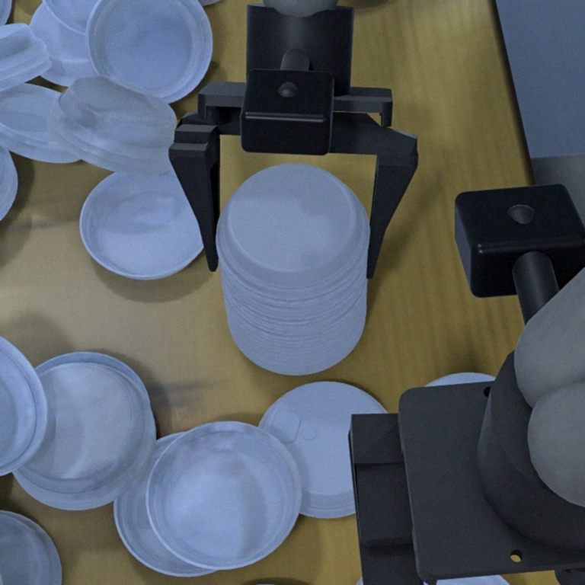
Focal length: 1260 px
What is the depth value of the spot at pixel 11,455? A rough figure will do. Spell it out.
Sixty-seven centimetres.
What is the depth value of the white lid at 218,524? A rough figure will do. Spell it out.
Sixty-nine centimetres.
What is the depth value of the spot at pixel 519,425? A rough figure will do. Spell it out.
Thirty-seven centimetres.
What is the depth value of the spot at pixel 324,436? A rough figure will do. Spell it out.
Seventy-two centimetres.
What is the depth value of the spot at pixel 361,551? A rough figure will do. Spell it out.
Forty-three centimetres.
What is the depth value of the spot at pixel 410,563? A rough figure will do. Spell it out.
Forty-three centimetres.
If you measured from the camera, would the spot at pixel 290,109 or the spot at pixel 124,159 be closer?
The spot at pixel 290,109.
